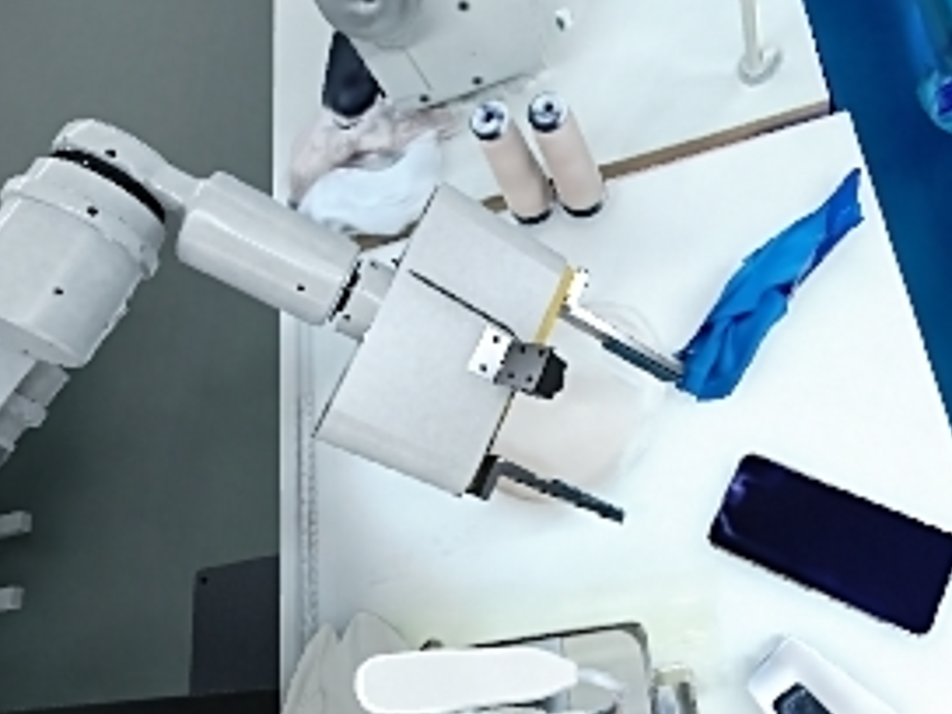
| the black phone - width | 8 cm. |
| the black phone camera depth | 50 cm. |
